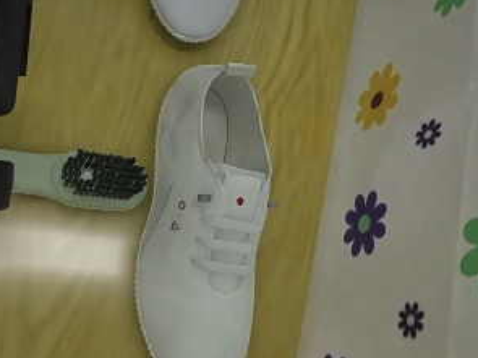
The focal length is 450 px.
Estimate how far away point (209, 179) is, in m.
0.317
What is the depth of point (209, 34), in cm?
39.0
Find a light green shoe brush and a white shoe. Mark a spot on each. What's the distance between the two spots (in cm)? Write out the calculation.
Light green shoe brush: at (122, 191), depth ~ 31.8 cm
White shoe: at (213, 256), depth ~ 32.6 cm
Offset in the image plane ~ 7.8 cm
Depth offset = 32.6 - 31.8 = 0.8 cm
Total distance = sqrt(offset in the image plane**2 + depth offset**2) = sqrt(7.8**2 + 0.8**2) = 7.8 cm
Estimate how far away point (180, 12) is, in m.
0.367
